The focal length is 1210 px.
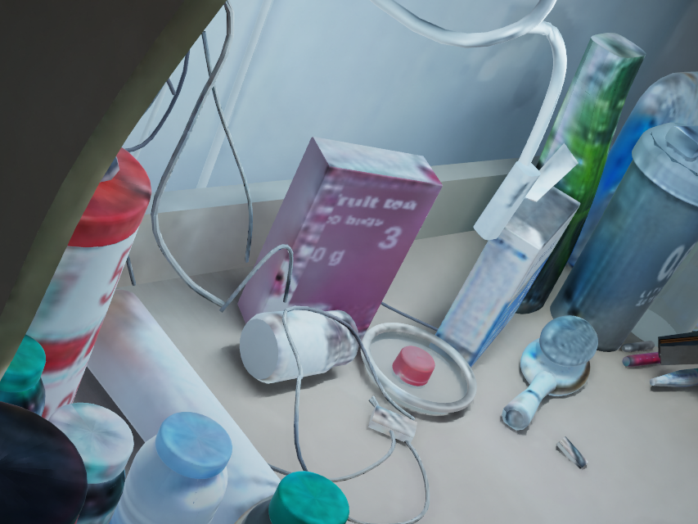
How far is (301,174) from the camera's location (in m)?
0.880

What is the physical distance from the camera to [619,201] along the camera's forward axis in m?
1.068

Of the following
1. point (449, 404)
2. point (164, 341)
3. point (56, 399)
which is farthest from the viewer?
point (449, 404)

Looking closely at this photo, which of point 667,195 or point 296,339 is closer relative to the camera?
point 296,339

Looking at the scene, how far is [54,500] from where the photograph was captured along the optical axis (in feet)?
1.855

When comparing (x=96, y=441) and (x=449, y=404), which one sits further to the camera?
(x=449, y=404)

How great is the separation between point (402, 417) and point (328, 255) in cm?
13.3

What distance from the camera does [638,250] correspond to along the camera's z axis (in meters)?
1.061

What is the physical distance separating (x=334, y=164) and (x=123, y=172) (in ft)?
0.655

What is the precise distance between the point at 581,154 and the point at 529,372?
195mm

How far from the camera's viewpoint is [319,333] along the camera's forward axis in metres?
0.882

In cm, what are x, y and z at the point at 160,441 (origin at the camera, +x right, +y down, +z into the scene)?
(-10.3, 9.8, 66.0)

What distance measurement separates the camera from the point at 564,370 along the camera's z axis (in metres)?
1.036

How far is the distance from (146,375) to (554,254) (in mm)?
452

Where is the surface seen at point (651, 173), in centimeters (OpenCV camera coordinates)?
(25.8, -7.5, 103.0)

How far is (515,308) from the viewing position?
107.7cm

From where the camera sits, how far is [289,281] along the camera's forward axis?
89.4 centimetres
